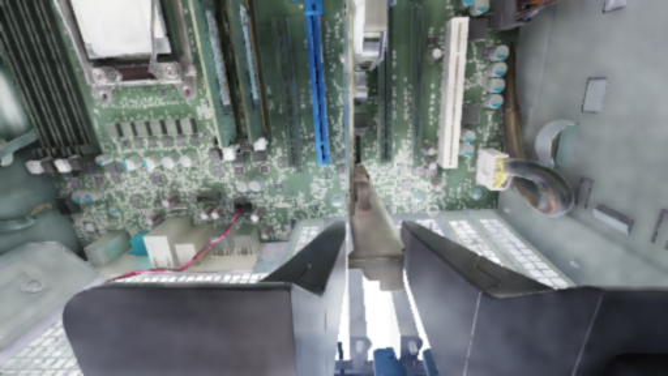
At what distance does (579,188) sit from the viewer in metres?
0.136

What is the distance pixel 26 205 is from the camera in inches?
7.80

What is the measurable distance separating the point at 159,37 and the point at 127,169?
0.091 metres

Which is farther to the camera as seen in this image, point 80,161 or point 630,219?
point 80,161

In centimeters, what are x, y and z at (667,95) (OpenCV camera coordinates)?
(11.2, -3.1, 9.7)

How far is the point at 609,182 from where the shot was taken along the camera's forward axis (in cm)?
12.0

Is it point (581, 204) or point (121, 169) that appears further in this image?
point (121, 169)

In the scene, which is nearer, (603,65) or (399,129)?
(603,65)

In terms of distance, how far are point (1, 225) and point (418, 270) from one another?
0.816 ft

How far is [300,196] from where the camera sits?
0.211 m

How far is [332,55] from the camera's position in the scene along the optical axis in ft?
0.586

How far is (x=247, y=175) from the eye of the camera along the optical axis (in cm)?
20.7

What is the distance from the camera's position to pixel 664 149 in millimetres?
99

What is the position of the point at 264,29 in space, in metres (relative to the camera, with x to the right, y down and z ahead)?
(-0.042, -0.096, 0.175)

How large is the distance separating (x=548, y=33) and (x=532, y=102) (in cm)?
3.5

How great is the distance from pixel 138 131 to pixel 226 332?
0.667ft

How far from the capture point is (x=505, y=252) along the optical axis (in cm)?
15.9
